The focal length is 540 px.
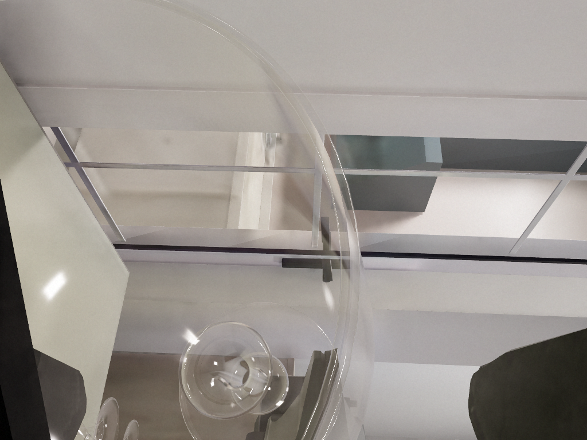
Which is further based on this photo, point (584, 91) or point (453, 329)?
point (453, 329)

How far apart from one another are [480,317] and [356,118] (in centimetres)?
124.7

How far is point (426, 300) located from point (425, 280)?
143mm

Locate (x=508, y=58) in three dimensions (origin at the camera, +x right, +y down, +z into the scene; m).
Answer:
(0.196, -0.147, 0.492)

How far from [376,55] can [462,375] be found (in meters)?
1.380

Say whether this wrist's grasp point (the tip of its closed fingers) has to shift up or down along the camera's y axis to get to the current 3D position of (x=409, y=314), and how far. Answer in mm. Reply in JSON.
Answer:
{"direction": "down", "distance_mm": 256}

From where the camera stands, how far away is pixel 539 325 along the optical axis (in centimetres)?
162.1

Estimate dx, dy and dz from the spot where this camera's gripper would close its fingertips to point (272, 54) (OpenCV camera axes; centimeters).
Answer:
(-1.5, -18.5, 38.2)

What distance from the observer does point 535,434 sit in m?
0.089

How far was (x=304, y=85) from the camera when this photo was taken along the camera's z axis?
1.750 feet

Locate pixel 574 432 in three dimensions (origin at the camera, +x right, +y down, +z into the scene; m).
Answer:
(0.040, 0.030, 0.076)

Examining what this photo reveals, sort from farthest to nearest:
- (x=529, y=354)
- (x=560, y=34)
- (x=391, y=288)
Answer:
(x=391, y=288)
(x=560, y=34)
(x=529, y=354)

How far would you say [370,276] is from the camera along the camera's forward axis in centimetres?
145.1

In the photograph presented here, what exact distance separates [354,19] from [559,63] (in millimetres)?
195

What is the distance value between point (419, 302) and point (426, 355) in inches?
6.09

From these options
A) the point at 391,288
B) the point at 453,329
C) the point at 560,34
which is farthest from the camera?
the point at 453,329

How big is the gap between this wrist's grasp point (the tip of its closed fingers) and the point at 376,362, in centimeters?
152.8

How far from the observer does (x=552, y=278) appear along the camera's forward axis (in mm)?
1411

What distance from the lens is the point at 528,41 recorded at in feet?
1.559

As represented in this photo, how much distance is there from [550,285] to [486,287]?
163 mm

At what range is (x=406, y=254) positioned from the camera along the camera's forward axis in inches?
52.49

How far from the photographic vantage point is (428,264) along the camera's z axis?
136.5 centimetres

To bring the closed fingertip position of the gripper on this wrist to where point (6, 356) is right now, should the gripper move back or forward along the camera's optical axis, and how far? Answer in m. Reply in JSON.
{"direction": "back", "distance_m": 0.096}

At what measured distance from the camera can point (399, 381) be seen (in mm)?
1735

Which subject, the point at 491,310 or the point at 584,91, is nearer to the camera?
the point at 584,91

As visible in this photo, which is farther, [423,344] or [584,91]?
[423,344]

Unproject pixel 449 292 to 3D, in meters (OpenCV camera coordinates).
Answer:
(0.436, 0.203, 1.518)
